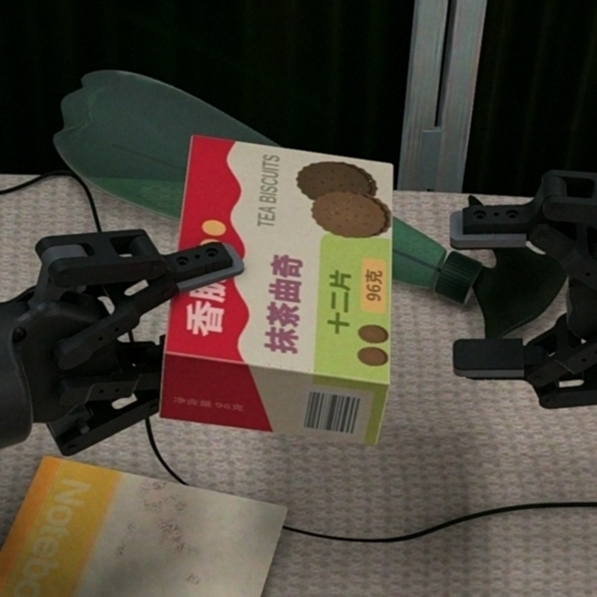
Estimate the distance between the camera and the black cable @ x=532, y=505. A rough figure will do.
Around 106 cm
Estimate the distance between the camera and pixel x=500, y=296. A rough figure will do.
Around 116 cm
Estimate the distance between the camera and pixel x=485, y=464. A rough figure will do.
Around 108 cm
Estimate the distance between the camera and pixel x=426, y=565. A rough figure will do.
Around 103 cm
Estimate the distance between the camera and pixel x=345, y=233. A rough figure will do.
Around 91 cm
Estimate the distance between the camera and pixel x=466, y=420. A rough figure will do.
Around 111 cm
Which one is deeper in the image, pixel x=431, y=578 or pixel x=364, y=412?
Pixel x=431, y=578
